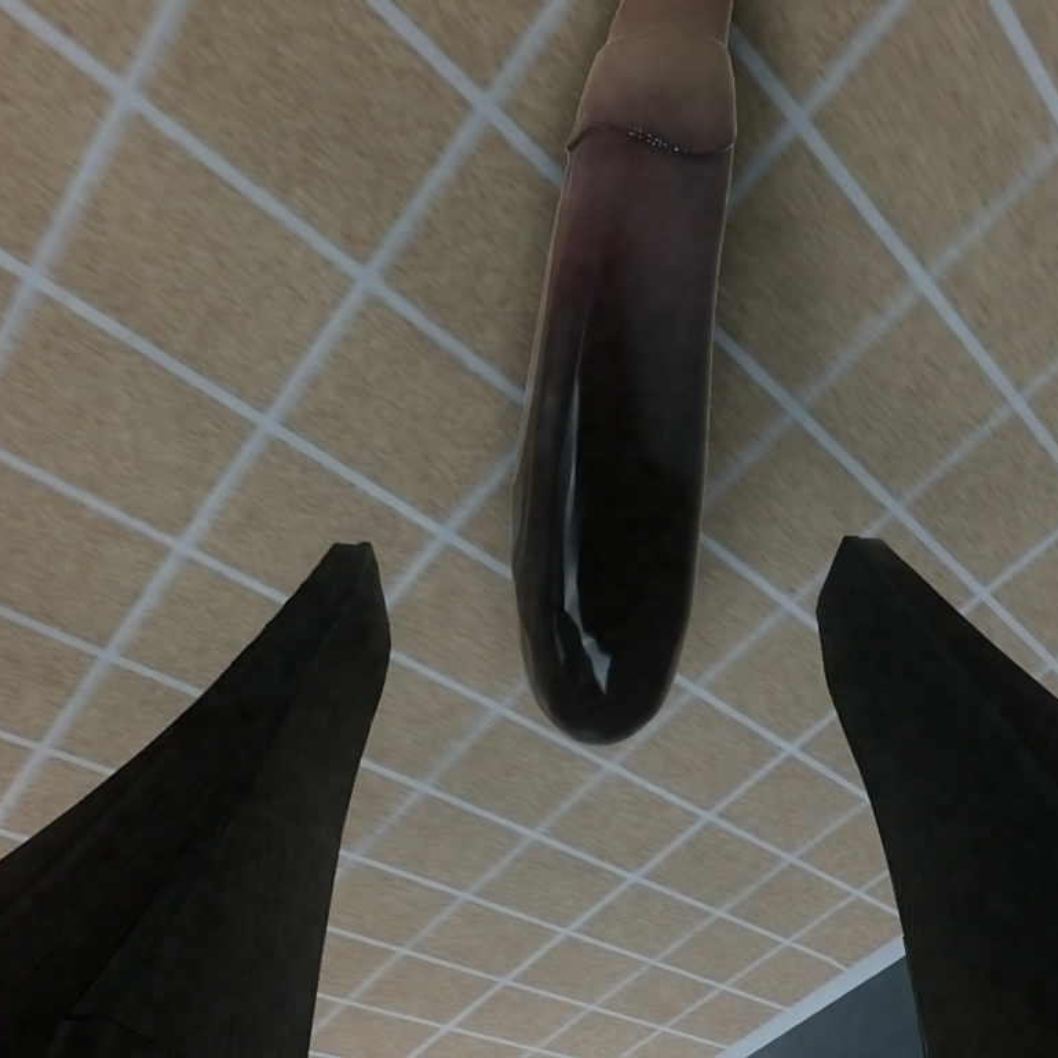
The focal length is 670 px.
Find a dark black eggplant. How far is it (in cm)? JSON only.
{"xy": [664, 161], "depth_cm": 10.6}
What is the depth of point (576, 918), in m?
0.255
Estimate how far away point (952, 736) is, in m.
0.080
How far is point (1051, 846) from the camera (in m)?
0.064
